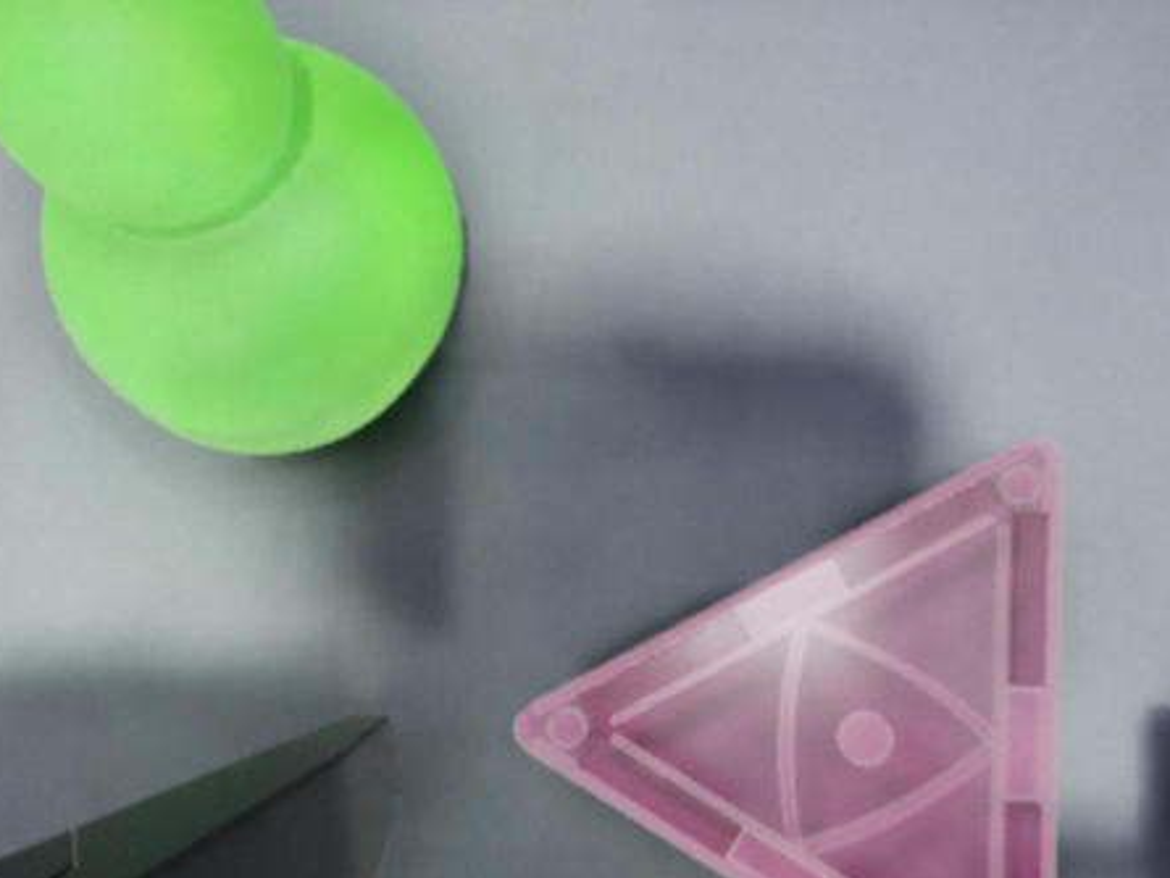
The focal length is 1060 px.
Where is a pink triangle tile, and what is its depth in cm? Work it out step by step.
Pixel: (900, 842)
Endpoints: (515, 733), (1059, 744)
Size in pixels = sqrt((1059 - 515)^2 + (744 - 733)^2) = 544 px
True size: about 6.3 cm
Distance from the camera = focal length * true size / size in pixels = 1060 * 6.3 / 544 = 12.3 cm
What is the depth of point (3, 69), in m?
0.090
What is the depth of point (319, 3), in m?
0.132
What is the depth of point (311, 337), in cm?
11.0
